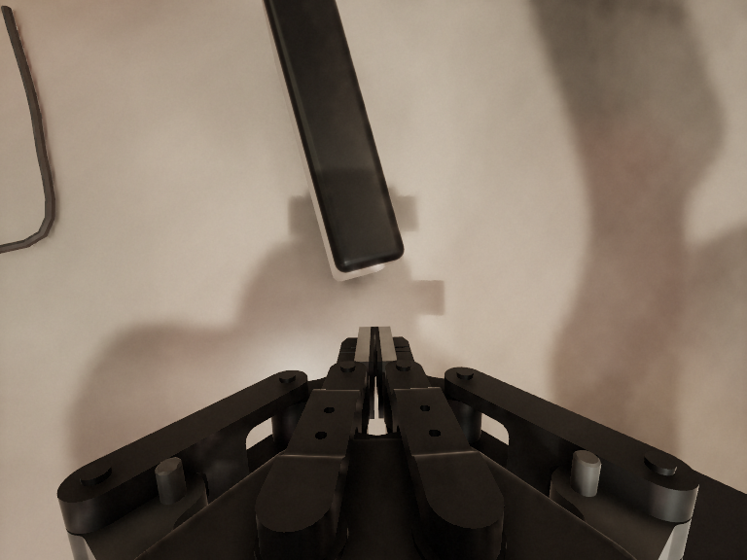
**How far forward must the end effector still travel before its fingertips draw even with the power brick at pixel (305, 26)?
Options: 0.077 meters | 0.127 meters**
0.077 meters

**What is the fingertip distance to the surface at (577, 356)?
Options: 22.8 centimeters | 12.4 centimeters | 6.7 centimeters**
22.8 centimeters

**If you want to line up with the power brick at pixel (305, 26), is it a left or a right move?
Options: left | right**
left

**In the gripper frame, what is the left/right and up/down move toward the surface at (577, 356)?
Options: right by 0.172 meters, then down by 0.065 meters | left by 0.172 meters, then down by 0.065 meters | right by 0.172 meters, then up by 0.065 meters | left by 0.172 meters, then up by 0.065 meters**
right by 0.172 meters, then down by 0.065 meters

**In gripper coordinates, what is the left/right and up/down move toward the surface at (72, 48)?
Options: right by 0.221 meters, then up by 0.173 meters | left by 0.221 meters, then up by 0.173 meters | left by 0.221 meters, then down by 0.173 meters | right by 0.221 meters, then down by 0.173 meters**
left by 0.221 meters, then up by 0.173 meters

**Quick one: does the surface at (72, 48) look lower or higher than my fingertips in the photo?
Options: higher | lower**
higher

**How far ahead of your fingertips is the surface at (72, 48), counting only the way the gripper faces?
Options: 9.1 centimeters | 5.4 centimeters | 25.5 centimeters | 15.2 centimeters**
15.2 centimeters

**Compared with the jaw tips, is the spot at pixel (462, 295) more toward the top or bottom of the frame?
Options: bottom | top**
top

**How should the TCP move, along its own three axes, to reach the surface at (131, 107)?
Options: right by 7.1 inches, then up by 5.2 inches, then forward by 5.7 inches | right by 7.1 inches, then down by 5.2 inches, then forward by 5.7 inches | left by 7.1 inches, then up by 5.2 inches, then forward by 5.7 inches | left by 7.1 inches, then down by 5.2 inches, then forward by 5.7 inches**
left by 7.1 inches, then up by 5.2 inches, then forward by 5.7 inches

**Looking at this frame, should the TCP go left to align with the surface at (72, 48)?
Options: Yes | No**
Yes

